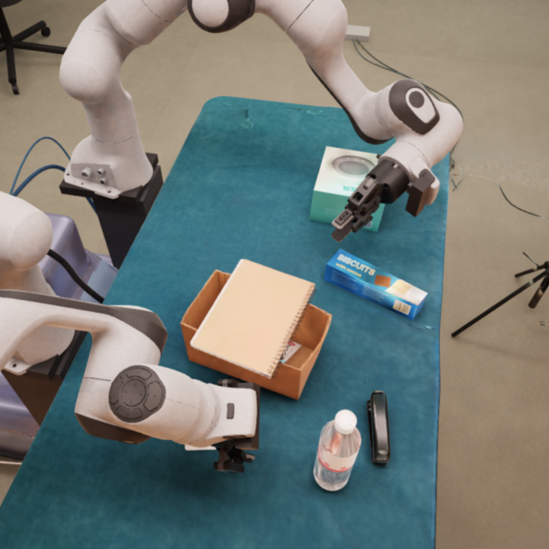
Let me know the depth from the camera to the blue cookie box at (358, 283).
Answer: 121.4 cm.
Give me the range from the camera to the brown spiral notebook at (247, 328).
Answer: 100.2 cm.
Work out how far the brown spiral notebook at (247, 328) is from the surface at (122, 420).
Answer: 36.7 cm.
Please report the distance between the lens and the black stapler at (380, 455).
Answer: 98.2 cm.
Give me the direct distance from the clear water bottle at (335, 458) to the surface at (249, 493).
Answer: 20.4 cm.
